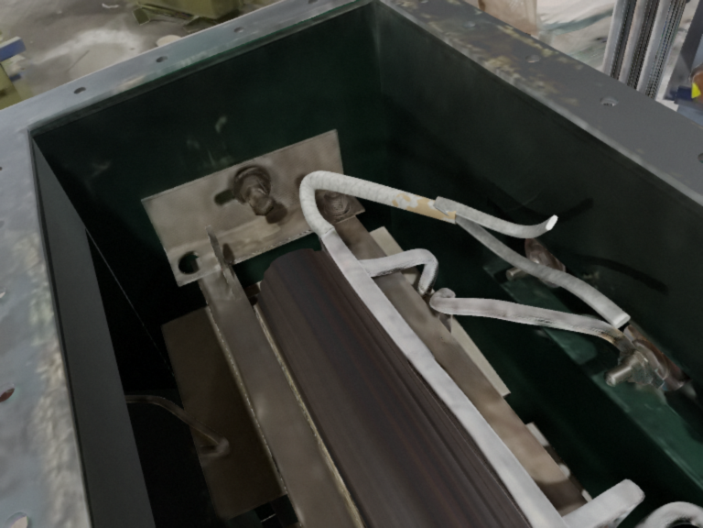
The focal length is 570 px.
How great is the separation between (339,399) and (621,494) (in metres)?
0.17

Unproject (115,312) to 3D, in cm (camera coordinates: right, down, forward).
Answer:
(-22.8, 4.7, 55.4)

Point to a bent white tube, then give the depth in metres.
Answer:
(351,186), 0.448 metres

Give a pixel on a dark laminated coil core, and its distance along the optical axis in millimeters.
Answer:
[335,362], 395 millimeters

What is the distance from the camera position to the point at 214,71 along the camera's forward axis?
0.46m

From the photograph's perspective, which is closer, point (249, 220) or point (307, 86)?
point (307, 86)

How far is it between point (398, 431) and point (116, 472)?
16.2 centimetres

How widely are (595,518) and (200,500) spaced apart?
389 millimetres

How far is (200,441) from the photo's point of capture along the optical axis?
47.2 cm

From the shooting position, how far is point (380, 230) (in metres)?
0.62

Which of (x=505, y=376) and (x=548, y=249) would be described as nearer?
(x=548, y=249)

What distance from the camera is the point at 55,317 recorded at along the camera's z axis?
282 millimetres

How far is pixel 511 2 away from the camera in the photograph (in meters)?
1.48

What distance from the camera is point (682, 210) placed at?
0.903 feet

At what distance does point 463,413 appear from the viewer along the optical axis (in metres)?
0.34

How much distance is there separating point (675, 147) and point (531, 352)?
0.23 metres

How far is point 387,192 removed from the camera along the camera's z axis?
42.7 centimetres

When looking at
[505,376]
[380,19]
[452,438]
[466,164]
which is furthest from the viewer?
[505,376]

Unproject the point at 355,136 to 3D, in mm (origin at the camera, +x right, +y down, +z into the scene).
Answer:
(4, -125, 560)
